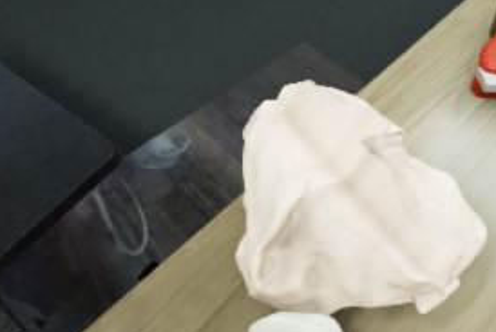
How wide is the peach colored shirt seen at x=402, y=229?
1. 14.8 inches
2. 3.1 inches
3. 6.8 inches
3
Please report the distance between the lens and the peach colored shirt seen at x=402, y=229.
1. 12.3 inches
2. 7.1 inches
1
